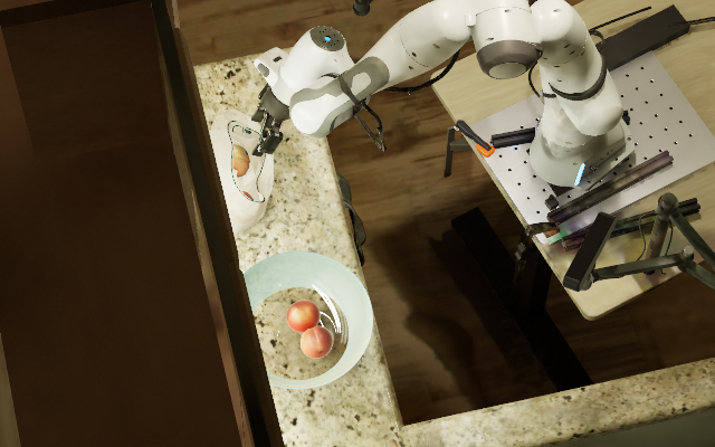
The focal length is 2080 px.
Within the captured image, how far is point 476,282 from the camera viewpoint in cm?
523.5

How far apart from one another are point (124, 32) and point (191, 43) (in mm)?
2774

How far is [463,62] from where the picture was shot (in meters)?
4.528

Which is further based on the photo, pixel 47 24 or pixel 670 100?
pixel 670 100

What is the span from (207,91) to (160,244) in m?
1.484

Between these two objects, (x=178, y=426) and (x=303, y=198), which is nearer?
(x=178, y=426)

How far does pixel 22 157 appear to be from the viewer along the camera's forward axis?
303.5cm

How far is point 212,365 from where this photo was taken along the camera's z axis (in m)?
2.889

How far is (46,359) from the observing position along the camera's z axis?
2891mm

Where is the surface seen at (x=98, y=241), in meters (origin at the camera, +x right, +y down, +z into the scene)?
(-0.370, 0.026, 2.974)

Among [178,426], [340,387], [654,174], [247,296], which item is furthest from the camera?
[654,174]

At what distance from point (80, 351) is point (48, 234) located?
0.191m

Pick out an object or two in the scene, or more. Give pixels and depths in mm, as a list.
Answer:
- red fruit (302, 317): 4110 mm

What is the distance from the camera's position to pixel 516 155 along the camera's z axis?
440.9 cm

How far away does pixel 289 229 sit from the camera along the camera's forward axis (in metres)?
4.277

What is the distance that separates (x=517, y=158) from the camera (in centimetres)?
440.6

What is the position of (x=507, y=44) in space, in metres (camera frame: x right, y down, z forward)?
(0.269, -0.321, 3.723)

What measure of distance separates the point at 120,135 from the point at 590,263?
44.20 inches
